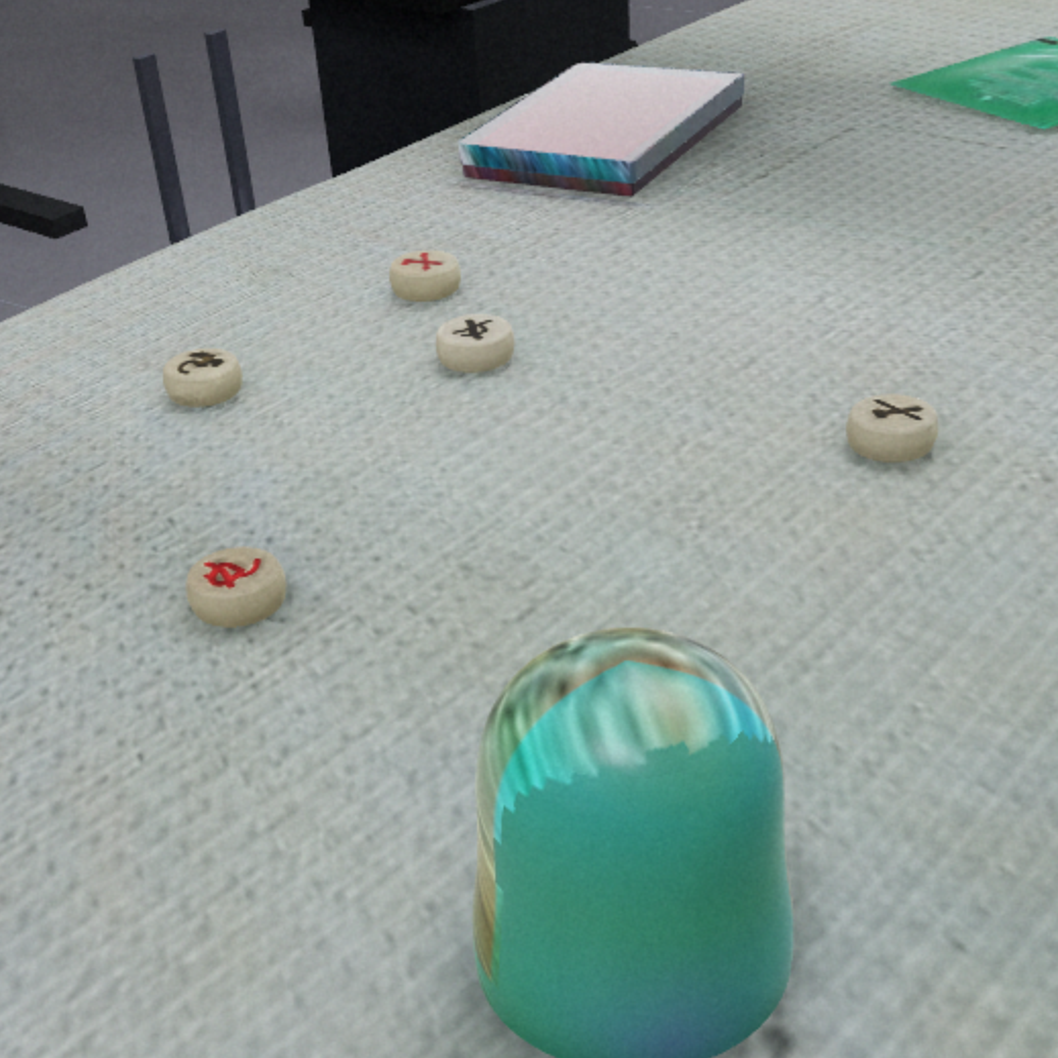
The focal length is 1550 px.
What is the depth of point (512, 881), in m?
0.263
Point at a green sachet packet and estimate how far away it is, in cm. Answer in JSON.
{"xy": [1032, 82], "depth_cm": 68.0}
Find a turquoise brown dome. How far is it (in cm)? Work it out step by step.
Pixel: (573, 781)
Endpoints: (477, 850), (786, 850)
Apparent size = 786 - 477 = 309 px
Actual size ~ 5.4 cm
Depth = focal length * actual size / apparent size = 1550 * 5.4 / 309 = 27.1 cm
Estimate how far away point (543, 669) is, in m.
0.262
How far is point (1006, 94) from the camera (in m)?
0.676
